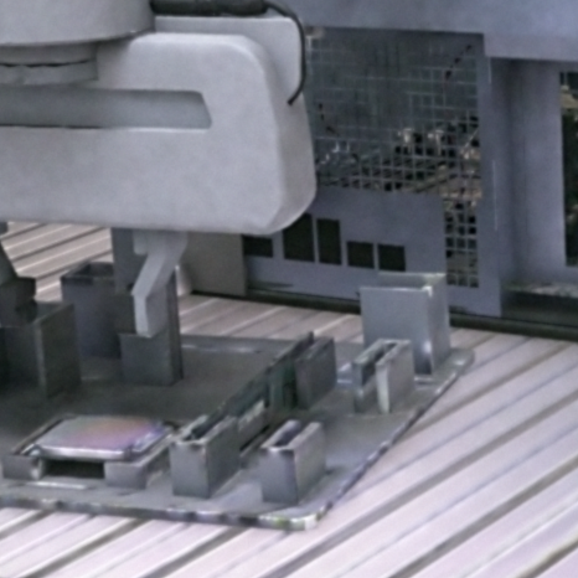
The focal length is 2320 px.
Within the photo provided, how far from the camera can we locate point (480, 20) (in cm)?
106.1

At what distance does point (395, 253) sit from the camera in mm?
1125

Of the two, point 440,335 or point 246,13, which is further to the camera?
point 440,335

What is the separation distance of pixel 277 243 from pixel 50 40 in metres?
0.32

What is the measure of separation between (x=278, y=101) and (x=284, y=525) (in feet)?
0.52

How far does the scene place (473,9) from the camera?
1.06 metres

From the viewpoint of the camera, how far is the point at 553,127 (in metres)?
1.08

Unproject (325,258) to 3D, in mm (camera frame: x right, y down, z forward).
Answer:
(18, -15, 1149)

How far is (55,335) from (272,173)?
19.6 cm

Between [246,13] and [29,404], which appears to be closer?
[246,13]

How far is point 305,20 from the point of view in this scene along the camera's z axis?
1.12 m

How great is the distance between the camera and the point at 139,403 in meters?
1.02

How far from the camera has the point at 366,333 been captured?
103.6cm

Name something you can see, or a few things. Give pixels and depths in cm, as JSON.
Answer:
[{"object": "silver processor chip", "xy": [115, 434], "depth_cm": 93.6}]

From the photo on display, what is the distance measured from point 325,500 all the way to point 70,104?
18.0 cm

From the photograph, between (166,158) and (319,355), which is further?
(319,355)

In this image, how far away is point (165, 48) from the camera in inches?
34.18

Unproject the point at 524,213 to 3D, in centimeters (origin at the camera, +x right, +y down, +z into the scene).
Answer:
(11.1, -3.5, 109.9)
